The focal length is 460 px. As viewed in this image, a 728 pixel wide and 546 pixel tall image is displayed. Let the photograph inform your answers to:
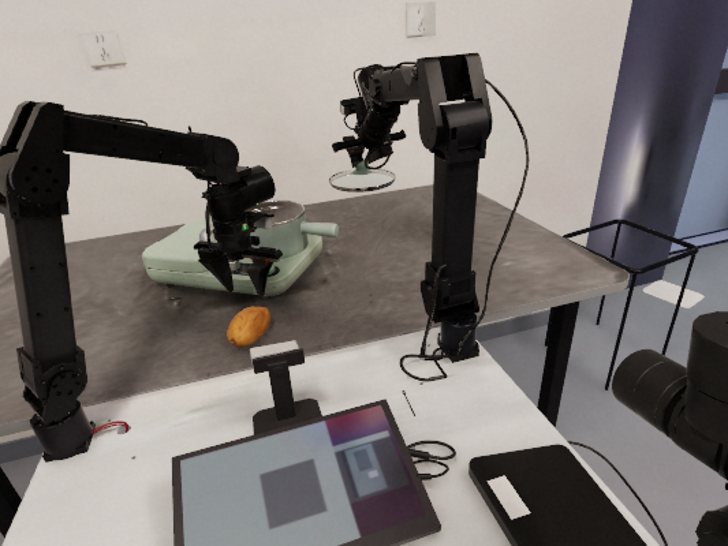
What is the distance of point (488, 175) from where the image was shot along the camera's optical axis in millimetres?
1683

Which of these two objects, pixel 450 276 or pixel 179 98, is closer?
pixel 450 276

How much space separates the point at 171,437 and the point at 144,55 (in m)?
1.02

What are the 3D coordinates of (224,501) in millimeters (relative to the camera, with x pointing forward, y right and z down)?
(517, -155, 254)

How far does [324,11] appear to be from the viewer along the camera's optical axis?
129.2cm

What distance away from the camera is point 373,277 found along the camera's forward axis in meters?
1.06

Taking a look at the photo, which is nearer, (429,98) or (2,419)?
(429,98)

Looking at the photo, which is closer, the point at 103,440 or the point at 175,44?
the point at 103,440

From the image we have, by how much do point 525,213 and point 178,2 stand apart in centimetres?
134.8

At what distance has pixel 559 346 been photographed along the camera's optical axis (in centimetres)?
111.2

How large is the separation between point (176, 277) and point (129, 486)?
515mm

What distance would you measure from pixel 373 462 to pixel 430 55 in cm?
127.1

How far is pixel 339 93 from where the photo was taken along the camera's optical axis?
1402 millimetres

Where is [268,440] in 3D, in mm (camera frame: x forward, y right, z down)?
(577, -119, 208)

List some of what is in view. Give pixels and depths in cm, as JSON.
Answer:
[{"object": "brown potato", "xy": [236, 333], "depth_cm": 83.4}, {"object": "lid", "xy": [342, 180], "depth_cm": 104.8}]

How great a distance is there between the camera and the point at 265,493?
525 mm

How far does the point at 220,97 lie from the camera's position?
131.1cm

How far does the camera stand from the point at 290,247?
1042mm
